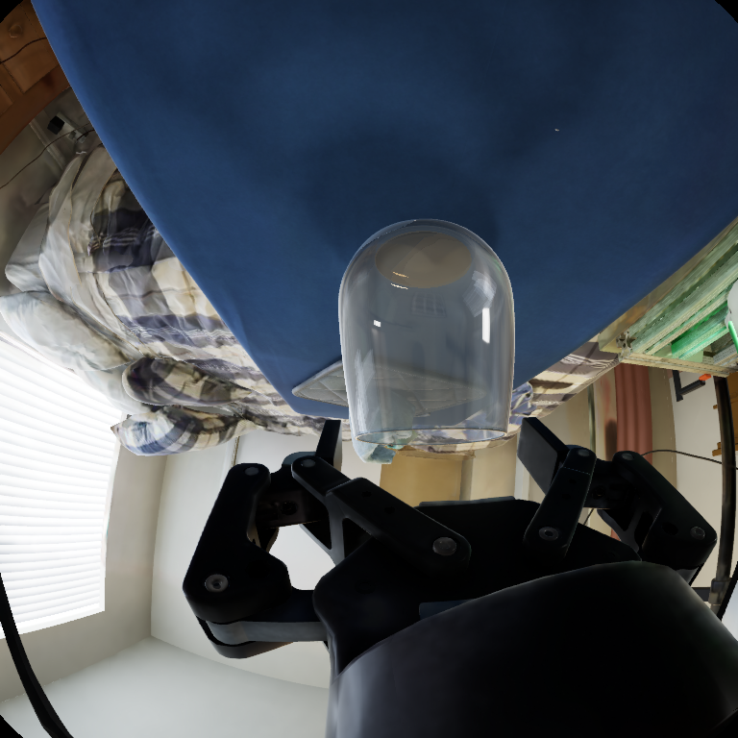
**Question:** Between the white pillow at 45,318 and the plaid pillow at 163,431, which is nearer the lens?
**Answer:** The white pillow

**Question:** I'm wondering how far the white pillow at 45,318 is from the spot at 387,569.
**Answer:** 1.063 m

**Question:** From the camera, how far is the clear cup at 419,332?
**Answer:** 0.130 m

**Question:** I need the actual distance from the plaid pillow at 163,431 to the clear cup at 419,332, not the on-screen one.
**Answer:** 1.656 m

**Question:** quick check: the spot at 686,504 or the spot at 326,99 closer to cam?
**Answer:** The spot at 686,504

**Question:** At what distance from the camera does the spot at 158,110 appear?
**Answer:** 0.097 m

